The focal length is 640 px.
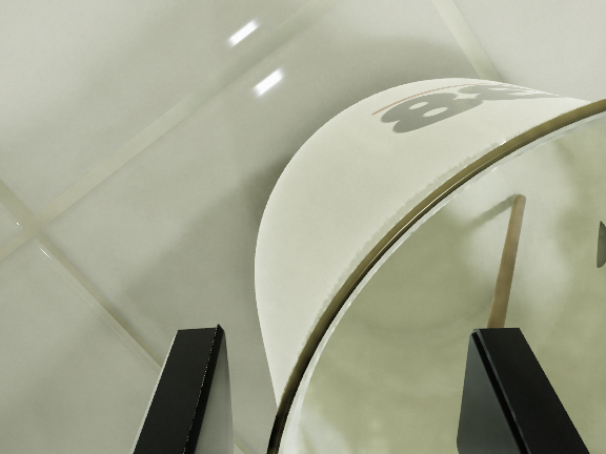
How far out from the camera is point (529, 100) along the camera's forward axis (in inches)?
3.57

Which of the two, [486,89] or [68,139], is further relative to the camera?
[68,139]

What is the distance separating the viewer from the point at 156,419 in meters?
0.07

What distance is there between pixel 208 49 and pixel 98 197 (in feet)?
0.14

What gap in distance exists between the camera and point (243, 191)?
0.520ft

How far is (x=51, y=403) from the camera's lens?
0.17 m

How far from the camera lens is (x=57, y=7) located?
5.59 inches

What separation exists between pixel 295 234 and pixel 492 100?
3.6cm

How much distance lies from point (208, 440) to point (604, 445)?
0.09 m

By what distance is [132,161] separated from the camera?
0.15 metres

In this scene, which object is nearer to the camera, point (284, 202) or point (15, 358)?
point (284, 202)

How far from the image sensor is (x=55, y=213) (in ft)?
0.51

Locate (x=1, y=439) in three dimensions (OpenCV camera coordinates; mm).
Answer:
(-78, 55, 168)

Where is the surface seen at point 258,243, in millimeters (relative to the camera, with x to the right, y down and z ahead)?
(-9, 3, 131)

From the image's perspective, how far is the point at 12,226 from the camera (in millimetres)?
154

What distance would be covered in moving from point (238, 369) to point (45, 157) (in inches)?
2.83

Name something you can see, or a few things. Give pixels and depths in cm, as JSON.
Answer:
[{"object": "wooden chopstick", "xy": [502, 280], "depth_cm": 13.4}]

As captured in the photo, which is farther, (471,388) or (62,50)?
(62,50)
